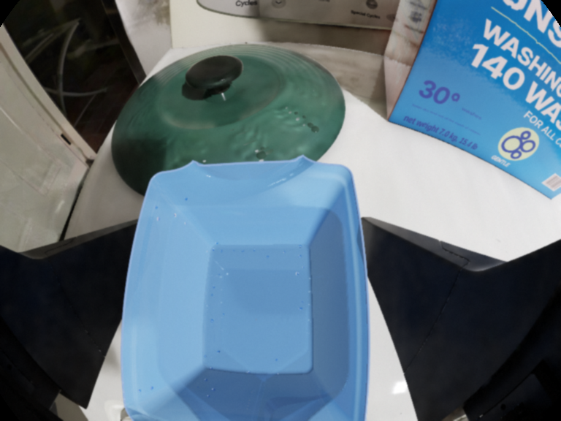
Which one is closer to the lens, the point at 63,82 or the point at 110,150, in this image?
The point at 110,150.
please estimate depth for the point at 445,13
0.084 m, roughly.
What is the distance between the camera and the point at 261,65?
0.214 m or so.
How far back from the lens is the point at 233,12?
It's about 0.235 m away.
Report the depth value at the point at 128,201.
0.161 m, roughly.
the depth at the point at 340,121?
Depth: 0.185 m.
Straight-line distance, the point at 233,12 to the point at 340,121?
approx 0.237 m
